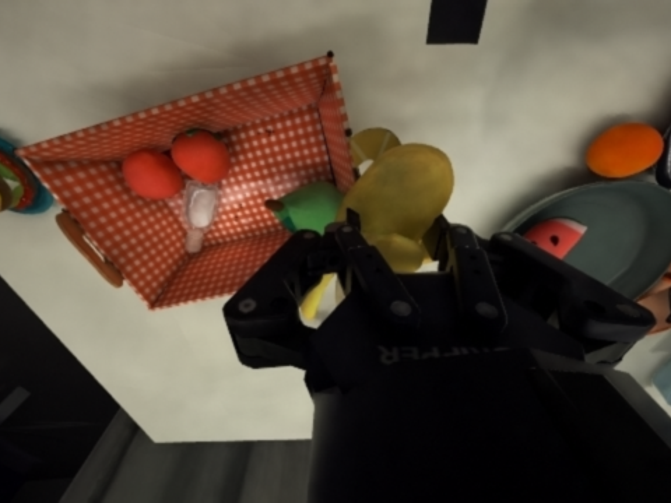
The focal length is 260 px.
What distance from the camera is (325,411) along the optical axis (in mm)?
58

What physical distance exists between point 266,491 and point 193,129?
849mm

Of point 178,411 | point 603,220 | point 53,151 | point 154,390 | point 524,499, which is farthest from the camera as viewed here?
point 178,411

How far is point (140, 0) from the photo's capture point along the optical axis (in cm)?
23.6

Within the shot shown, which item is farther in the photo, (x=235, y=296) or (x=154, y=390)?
(x=154, y=390)

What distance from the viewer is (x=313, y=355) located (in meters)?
0.07

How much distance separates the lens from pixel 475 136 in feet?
0.96

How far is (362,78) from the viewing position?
0.868ft

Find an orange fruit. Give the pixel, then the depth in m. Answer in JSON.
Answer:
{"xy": [639, 148], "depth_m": 0.254}

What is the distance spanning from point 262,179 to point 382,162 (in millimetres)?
208

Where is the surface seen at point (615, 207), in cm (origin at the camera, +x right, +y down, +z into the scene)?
(35.9, -5.7, 32.8)

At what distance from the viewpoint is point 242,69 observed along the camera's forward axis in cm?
26.2

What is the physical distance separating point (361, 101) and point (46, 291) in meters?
0.55

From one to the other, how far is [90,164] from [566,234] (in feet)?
1.66

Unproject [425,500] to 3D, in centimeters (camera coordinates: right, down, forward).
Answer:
(1.2, 3.2, 3.3)

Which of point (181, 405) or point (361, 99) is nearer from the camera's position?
point (361, 99)

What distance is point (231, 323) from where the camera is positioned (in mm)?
82

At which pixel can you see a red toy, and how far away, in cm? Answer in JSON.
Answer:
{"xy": [200, 151], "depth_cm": 24.2}

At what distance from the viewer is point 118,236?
27.5 centimetres
